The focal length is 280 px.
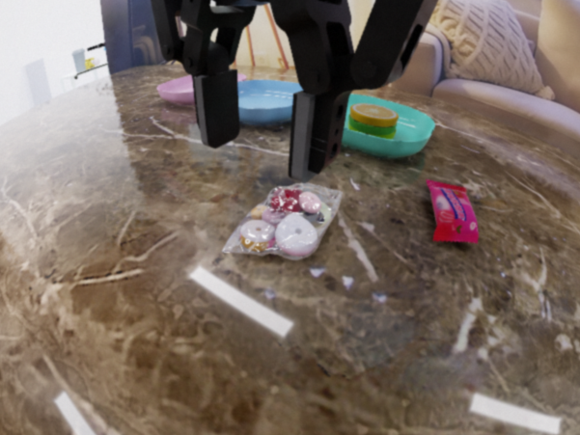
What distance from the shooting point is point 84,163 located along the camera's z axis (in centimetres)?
23.3

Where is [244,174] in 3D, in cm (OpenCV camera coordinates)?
(-3.5, -3.4, 21.1)

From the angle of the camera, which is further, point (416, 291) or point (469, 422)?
point (416, 291)

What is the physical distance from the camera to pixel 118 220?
166 millimetres

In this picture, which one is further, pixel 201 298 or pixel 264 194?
pixel 264 194

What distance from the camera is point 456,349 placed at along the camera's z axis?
102 millimetres

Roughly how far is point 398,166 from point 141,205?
0.21 metres

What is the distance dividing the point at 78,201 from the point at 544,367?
333mm

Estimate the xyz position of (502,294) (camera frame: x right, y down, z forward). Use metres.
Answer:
(0.122, 0.045, 0.123)

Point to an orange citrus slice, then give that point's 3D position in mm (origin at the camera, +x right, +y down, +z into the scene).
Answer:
(361,111), at (70, -104, 252)

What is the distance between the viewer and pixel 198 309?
12.0 centimetres

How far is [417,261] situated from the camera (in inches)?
5.69

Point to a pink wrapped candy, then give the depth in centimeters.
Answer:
[457, 229], 15.4 centimeters

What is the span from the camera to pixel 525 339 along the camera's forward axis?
99mm

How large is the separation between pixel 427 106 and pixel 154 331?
0.47 metres

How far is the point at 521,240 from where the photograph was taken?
0.16 metres

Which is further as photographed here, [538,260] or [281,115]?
[281,115]

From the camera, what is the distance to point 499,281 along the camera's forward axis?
130 millimetres

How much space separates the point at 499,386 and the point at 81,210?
0.931ft
